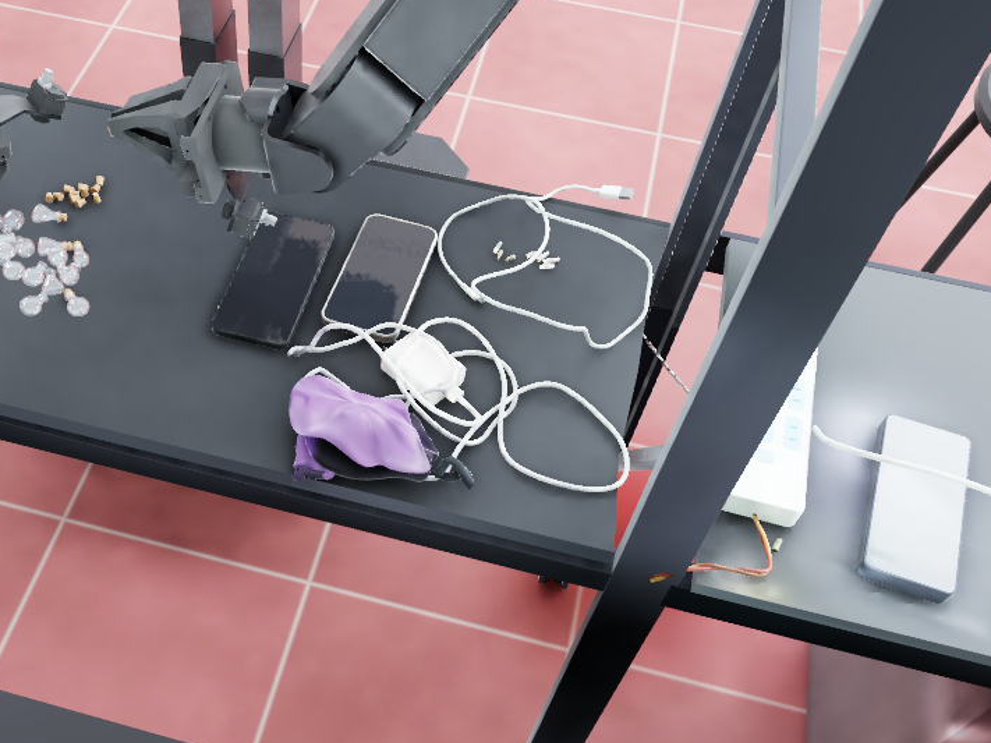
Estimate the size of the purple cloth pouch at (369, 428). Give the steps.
Real size: about 10.8 cm
Endpoints: (293, 427), (423, 429)
Size in pixels = sqrt((423 - 293)^2 + (429 - 427)^2) = 130 px
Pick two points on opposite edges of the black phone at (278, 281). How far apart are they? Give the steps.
Real size: about 7.6 cm
Endpoints: (238, 264), (309, 295)
Size in pixels = sqrt((309 - 238)^2 + (295 - 264)^2) = 77 px
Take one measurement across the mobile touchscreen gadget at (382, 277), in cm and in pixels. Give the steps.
Real size: about 7.5 cm
Endpoints: (344, 262), (416, 292)
Size in pixels = sqrt((416 - 344)^2 + (292 - 262)^2) = 78 px
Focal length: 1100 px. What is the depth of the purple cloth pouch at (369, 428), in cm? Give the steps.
Depth = focal length * real size / size in pixels = 1100 * 10.8 / 130 = 91.4 cm
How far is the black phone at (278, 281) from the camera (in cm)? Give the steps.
Depth = focal length * real size / size in pixels = 1100 * 7.6 / 77 = 108.6 cm
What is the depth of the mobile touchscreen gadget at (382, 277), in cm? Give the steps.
Depth = focal length * real size / size in pixels = 1100 * 7.5 / 78 = 105.8 cm
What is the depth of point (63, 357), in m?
0.972
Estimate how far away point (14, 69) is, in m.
2.318
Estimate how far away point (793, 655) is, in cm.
162.1
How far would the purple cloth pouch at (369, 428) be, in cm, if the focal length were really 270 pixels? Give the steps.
Depth = focal length * real size / size in pixels = 270 * 10.8 / 130 = 22.4 cm
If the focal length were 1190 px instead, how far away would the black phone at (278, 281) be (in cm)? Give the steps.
Depth = focal length * real size / size in pixels = 1190 * 7.6 / 77 = 117.5 cm
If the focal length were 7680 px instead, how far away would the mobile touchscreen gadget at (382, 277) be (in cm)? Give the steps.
Depth = focal length * real size / size in pixels = 7680 * 7.5 / 78 = 738.5 cm
